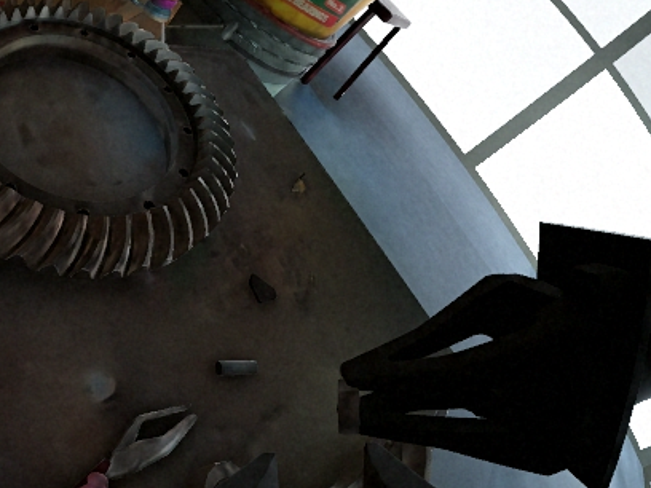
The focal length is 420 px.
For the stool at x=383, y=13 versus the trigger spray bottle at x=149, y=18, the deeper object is the stool.
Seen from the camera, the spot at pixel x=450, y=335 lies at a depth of 14.7 cm.
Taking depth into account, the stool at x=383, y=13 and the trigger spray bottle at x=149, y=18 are 91.7 cm apart.
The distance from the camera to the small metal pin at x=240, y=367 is 27.9 cm.
